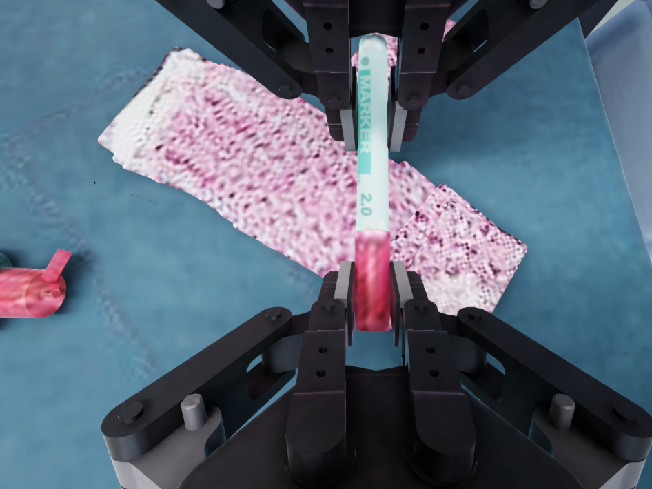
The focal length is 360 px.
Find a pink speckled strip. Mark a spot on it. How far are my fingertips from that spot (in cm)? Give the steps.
Where the fingertips would meet: at (372, 286), depth ≈ 16.8 cm
Pink speckled strip: at (264, 201), depth ≈ 23.5 cm
Forward = object depth − fingertip depth = 23.5 − 16.8 = 6.7 cm
Right of the fingertips ≈ -6.9 cm
Down from the fingertips ≈ -4.5 cm
Distance = √(forward² + right² + down²) = √(6.7² + (-6.9)² + (-4.5)²) = 10.6 cm
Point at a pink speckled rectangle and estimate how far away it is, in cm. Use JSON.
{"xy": [426, 218], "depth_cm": 23.0}
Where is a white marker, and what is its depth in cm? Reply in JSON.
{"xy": [367, 161], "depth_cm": 17.1}
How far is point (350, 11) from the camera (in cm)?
10.6
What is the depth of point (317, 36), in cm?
10.7
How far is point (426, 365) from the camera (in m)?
0.094
